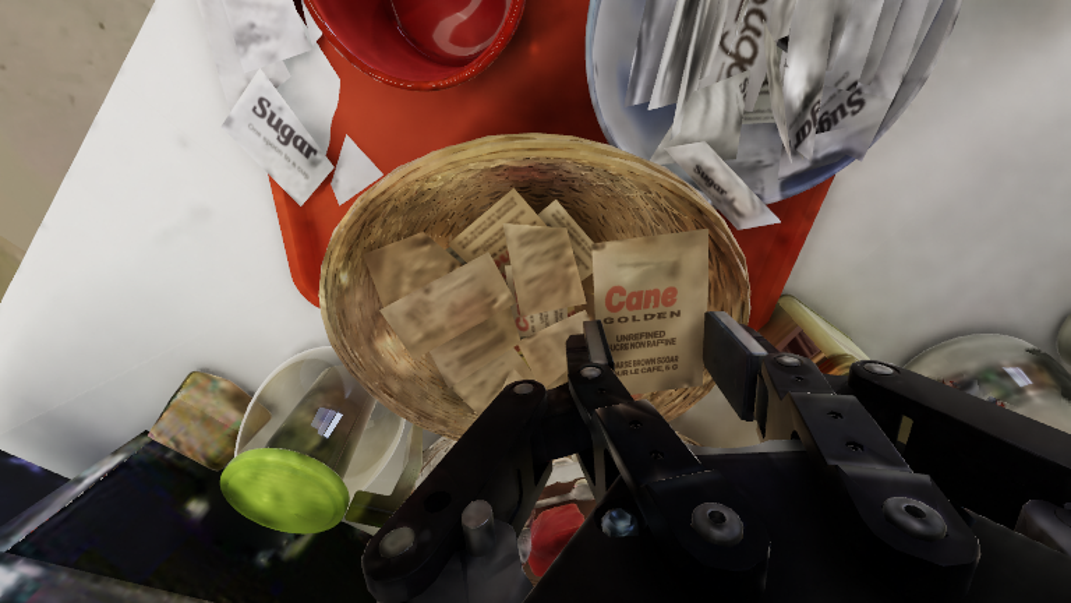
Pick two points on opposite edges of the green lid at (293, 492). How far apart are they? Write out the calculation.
Real size ~ 8.1 cm
Edges: (224, 470), (345, 510)
Size in pixels = sqrt((345 - 224)**2 + (510 - 470)**2) = 127 px
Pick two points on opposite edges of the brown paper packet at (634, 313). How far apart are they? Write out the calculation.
Real size ~ 3.9 cm
Edges: (595, 315), (706, 310)
Size in pixels = sqrt((706 - 595)**2 + (315 - 310)**2) = 111 px
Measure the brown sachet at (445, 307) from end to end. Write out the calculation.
Real size ~ 7.7 cm
Edges: (396, 334), (501, 277)
Size in pixels = sqrt((501 - 396)**2 + (334 - 277)**2) = 119 px
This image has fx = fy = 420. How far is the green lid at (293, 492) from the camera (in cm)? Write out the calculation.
Distance = focal length * real size / size in pixels = 420 * 8.1 / 127 = 26.8 cm
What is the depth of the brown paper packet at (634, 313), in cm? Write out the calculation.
Distance = focal length * real size / size in pixels = 420 * 3.9 / 111 = 14.8 cm
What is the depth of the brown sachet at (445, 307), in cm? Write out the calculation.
Distance = focal length * real size / size in pixels = 420 * 7.7 / 119 = 27.2 cm
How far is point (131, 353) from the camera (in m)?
0.374
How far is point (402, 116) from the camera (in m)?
0.262
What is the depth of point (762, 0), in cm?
18.4
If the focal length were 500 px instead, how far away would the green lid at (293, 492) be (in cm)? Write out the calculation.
Distance = focal length * real size / size in pixels = 500 * 8.1 / 127 = 31.9 cm
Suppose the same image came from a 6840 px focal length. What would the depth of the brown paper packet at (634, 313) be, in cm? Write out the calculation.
Distance = focal length * real size / size in pixels = 6840 * 3.9 / 111 = 240.3 cm
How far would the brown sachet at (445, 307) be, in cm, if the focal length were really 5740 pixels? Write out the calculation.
Distance = focal length * real size / size in pixels = 5740 * 7.7 / 119 = 371.4 cm
